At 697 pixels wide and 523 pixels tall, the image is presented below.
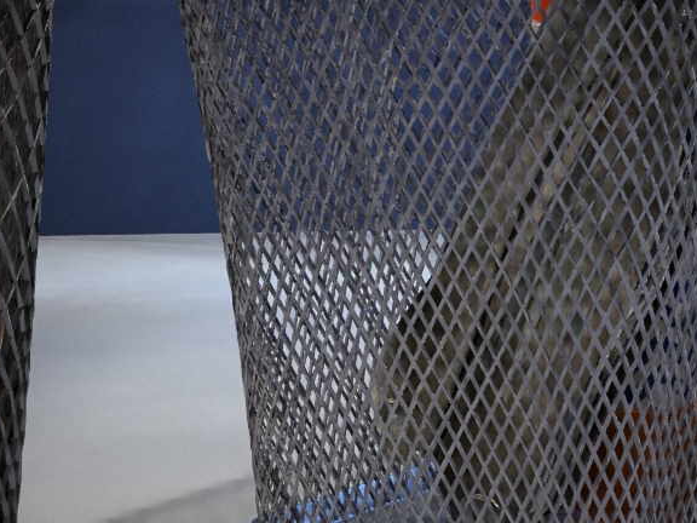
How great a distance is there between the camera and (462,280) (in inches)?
21.38

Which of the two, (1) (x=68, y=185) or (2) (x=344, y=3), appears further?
(1) (x=68, y=185)

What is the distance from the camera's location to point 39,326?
84.3 cm

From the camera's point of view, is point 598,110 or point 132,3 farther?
point 132,3

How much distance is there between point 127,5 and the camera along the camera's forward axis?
1.033 meters

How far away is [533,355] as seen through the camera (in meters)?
0.541

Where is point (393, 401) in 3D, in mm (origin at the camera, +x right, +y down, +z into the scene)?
(7, 22, 554)

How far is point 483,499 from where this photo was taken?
1.799ft

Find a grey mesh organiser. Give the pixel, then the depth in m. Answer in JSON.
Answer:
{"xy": [24, 72], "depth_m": 0.347}

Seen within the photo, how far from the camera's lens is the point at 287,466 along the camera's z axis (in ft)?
1.797

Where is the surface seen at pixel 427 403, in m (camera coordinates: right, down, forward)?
(0.012, 0.022, 0.551)

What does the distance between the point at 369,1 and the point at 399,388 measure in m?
0.068

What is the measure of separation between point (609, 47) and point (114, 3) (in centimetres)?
54.3

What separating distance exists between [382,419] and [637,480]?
5.2 cm

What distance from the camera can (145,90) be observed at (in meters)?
1.035

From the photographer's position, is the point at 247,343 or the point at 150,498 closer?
the point at 247,343

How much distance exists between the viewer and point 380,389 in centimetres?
53.4

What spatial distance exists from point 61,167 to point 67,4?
0.160 feet
